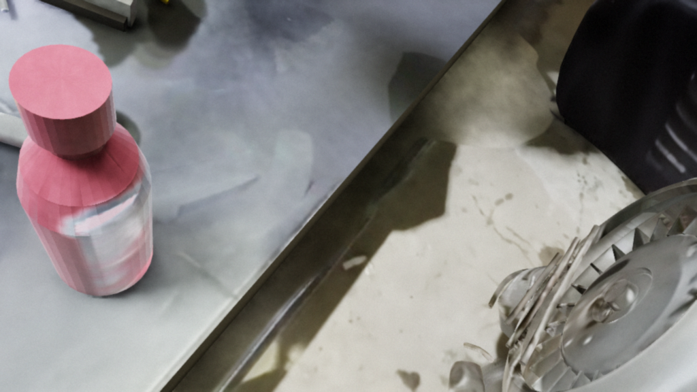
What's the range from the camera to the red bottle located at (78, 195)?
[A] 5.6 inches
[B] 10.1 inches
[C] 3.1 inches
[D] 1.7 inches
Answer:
B
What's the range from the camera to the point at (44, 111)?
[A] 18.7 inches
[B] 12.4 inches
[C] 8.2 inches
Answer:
C
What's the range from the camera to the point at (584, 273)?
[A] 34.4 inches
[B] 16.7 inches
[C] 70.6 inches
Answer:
B
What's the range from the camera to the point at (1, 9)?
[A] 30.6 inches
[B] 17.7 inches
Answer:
B
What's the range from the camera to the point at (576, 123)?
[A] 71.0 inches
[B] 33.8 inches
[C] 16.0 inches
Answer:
B
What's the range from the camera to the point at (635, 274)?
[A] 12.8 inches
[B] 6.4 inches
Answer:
A
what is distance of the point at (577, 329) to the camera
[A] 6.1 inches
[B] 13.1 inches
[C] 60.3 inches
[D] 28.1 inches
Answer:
B
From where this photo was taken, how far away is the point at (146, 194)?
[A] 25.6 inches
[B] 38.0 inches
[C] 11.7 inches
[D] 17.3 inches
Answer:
C
